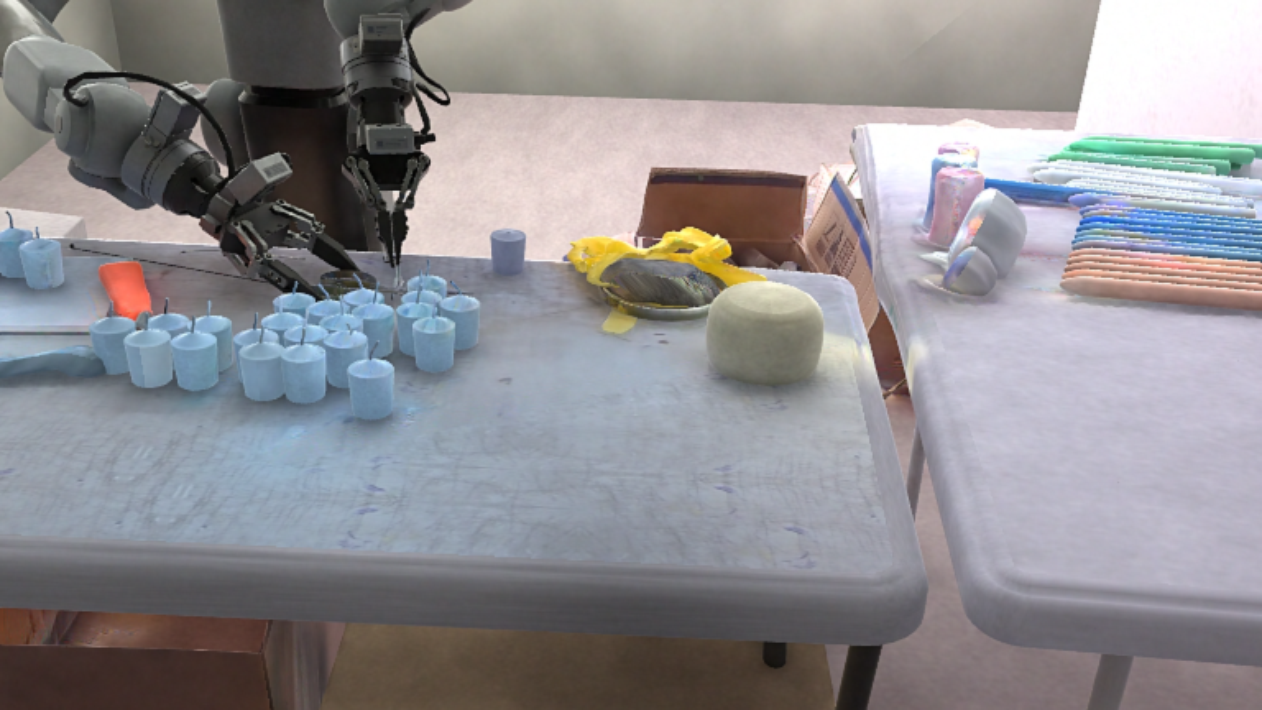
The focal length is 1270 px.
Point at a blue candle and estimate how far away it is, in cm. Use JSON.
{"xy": [260, 375], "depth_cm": 107.2}
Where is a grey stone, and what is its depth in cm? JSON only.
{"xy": [636, 272], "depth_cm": 129.7}
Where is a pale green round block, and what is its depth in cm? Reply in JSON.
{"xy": [784, 345], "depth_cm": 113.2}
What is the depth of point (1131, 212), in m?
1.545
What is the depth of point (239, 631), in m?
1.603
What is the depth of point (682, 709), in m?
1.232
